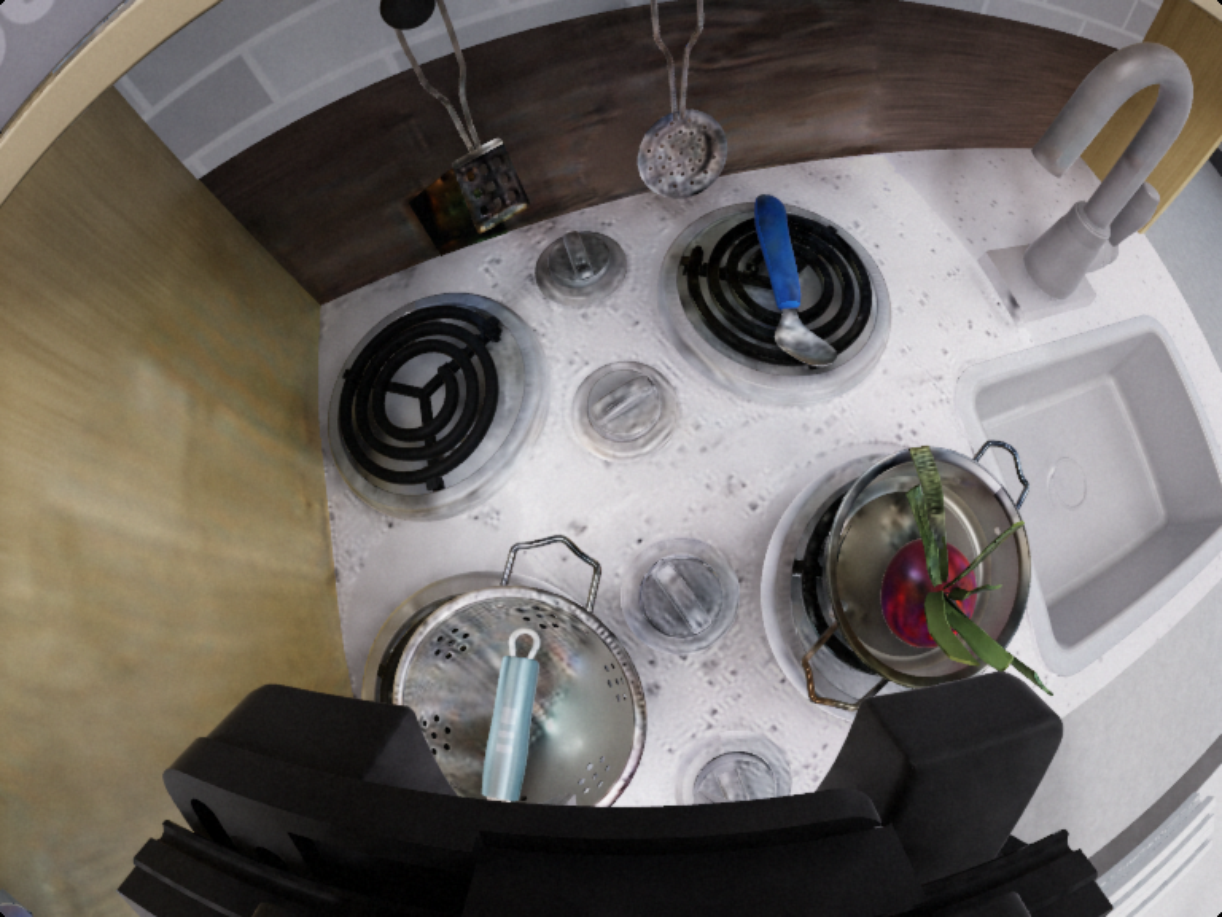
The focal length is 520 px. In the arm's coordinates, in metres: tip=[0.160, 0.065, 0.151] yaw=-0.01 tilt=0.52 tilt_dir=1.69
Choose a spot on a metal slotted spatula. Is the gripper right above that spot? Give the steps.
Metal slotted spatula: at (492, 145)
Spot straight below the gripper: (648, 737)
Error right in the image ≈ -0.059 m
Error up in the image ≈ 0.253 m
Image right, in the arm's axes = (cos(yaw), sin(yaw)) = (cos(-0.01), sin(-0.01)) = (1.000, -0.010)
Image up, in the arm's axes = (-sin(yaw), cos(yaw)) = (0.010, 1.000)
Move = error right * image right + error up * image up = -0.059 * (1.000, -0.010) + 0.253 * (0.010, 1.000) = (-0.056, 0.254) m
New position = tip + move = (0.160, 0.065) + (-0.056, 0.254) = (0.104, 0.319) m
Length of the move = sqrt((-0.056)^2 + 0.254^2) = 0.260 m
Lined up (within 0.02 m)? 0.260 >= 0.02, so no
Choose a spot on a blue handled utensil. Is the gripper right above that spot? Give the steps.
Blue handled utensil: at (796, 338)
Spot straight below the gripper: (648, 737)
Error right in the image ≈ 0.078 m
Error up in the image ≈ 0.186 m
Image right, in the arm's axes = (cos(yaw), sin(yaw)) = (cos(-0.01), sin(-0.01)) = (1.000, -0.010)
Image up, in the arm's axes = (-sin(yaw), cos(yaw)) = (0.010, 1.000)
Move = error right * image right + error up * image up = 0.078 * (1.000, -0.010) + 0.186 * (0.010, 1.000) = (0.080, 0.185) m
New position = tip + move = (0.160, 0.065) + (0.080, 0.185) = (0.240, 0.250) m
Length of the move = sqrt(0.080^2 + 0.185^2) = 0.202 m
Lined up (within 0.02 m)? 0.202 >= 0.02, so no
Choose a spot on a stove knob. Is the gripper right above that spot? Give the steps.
Stove knob: at (688, 591)
Spot straight below the gripper: (648, 737)
Error right in the image ≈ 0.018 m
Error up in the image ≈ 0.067 m
Image right, in the arm's axes = (cos(yaw), sin(yaw)) = (cos(-0.01), sin(-0.01)) = (1.000, -0.010)
Image up, in the arm's axes = (-sin(yaw), cos(yaw)) = (0.010, 1.000)
Move = error right * image right + error up * image up = 0.018 * (1.000, -0.010) + 0.067 * (0.010, 1.000) = (0.019, 0.067) m
New position = tip + move = (0.160, 0.065) + (0.019, 0.067) = (0.179, 0.132) m
Length of the move = sqrt(0.019^2 + 0.067^2) = 0.070 m
Lined up (within 0.02 m)? 0.070 >= 0.02, so no
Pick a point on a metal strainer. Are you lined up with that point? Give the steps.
Metal strainer: at (661, 188)
Spot straight below the gripper: (648, 737)
Error right in the image ≈ 0.015 m
Error up in the image ≈ 0.250 m
Image right, in the arm's axes = (cos(yaw), sin(yaw)) = (cos(-0.01), sin(-0.01)) = (1.000, -0.010)
Image up, in the arm's axes = (-sin(yaw), cos(yaw)) = (0.010, 1.000)
Move = error right * image right + error up * image up = 0.015 * (1.000, -0.010) + 0.250 * (0.010, 1.000) = (0.017, 0.250) m
New position = tip + move = (0.160, 0.065) + (0.017, 0.250) = (0.177, 0.315) m
Length of the move = sqrt(0.017^2 + 0.250^2) = 0.251 m
Lined up (within 0.02 m)? 0.251 >= 0.02, so no
